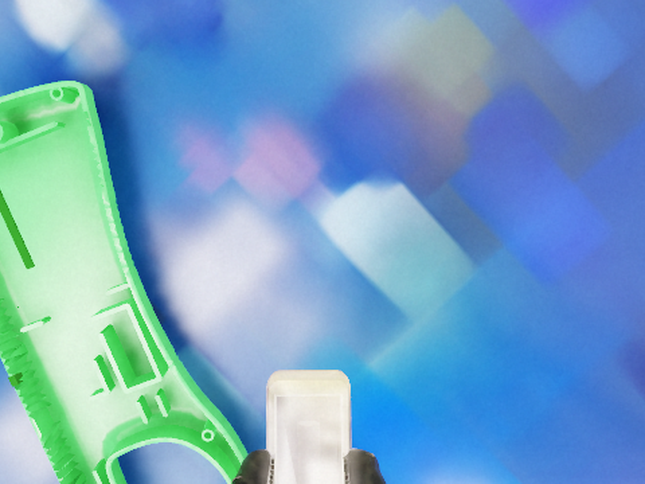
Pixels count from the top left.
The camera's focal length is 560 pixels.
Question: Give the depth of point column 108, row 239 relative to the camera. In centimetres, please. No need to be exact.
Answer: 13 cm

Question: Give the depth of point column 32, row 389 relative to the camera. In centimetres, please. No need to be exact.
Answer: 13 cm

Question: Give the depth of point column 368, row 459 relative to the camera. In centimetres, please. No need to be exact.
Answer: 9 cm

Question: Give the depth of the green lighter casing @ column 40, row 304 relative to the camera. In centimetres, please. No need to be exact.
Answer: 13 cm

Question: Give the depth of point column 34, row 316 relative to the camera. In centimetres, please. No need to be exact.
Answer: 13 cm

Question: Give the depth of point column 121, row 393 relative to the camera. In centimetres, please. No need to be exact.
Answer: 13 cm

